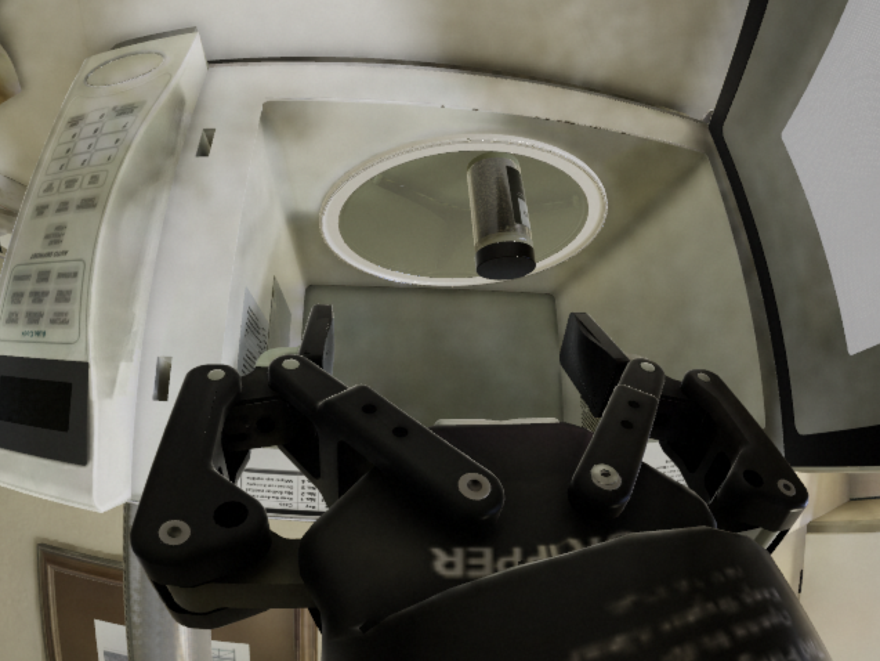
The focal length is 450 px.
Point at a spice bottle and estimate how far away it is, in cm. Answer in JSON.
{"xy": [491, 205], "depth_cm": 31.4}
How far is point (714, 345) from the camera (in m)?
0.289
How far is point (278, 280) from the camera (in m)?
0.395
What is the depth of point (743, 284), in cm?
25.7
